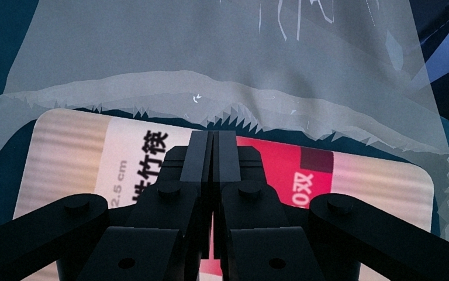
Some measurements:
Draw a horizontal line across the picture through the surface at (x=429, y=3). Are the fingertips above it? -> no
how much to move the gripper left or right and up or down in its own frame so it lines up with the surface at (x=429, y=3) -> 192 millimeters right and 27 millimeters up
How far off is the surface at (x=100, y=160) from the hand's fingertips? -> 118 millimeters
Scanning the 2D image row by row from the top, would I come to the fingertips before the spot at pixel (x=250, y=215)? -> yes
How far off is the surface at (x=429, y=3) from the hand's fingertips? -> 349 millimeters
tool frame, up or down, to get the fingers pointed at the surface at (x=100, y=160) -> down
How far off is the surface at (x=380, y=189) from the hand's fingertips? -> 132 millimeters
